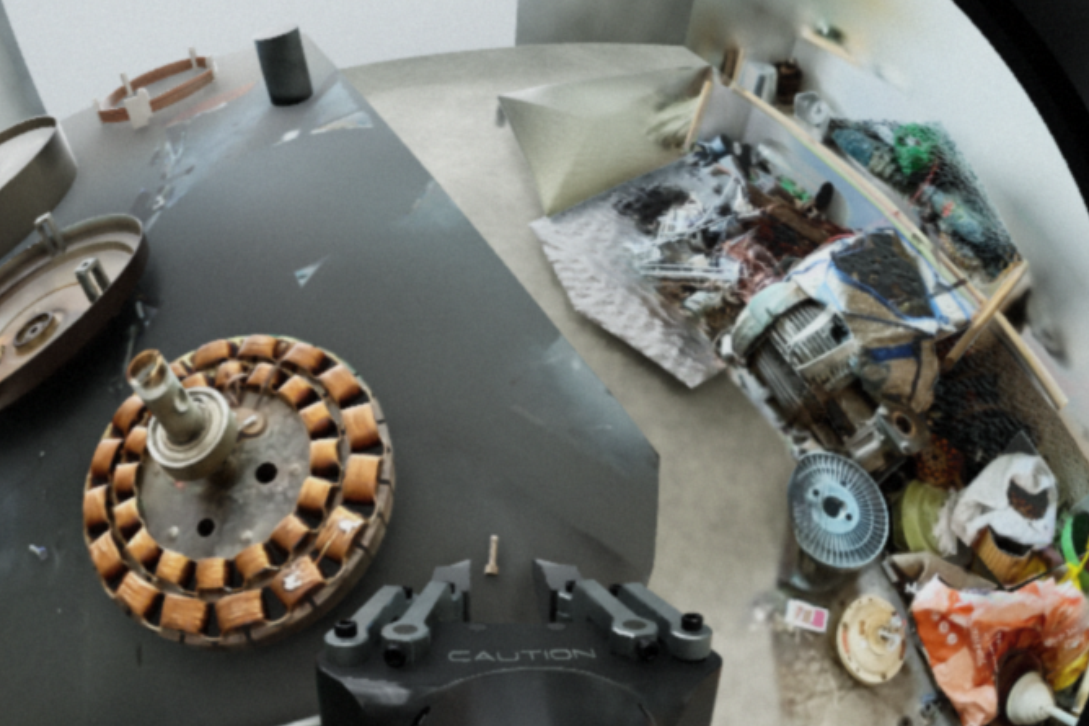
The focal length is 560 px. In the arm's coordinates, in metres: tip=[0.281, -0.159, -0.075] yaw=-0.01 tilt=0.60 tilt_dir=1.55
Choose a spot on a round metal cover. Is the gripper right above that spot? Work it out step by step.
Round metal cover: pixel (52, 289)
Spot straight below the gripper: (500, 572)
Error right in the image ~ -0.339 m
Error up in the image ~ 0.197 m
Image right, in the arm's axes = (cos(yaw), sin(yaw)) = (cos(-0.01), sin(-0.01)) = (1.000, -0.010)
Image up, in the arm's axes = (-sin(yaw), cos(yaw)) = (0.010, 1.000)
Move = error right * image right + error up * image up = -0.339 * (1.000, -0.010) + 0.197 * (0.010, 1.000) = (-0.337, 0.200) m
Target = tip + move = (0.281, -0.159) + (-0.337, 0.200) = (-0.056, 0.041) m
Length of the move = sqrt((-0.337)**2 + 0.200**2) = 0.392 m
Lined up (within 0.02 m)? 0.392 >= 0.02, so no
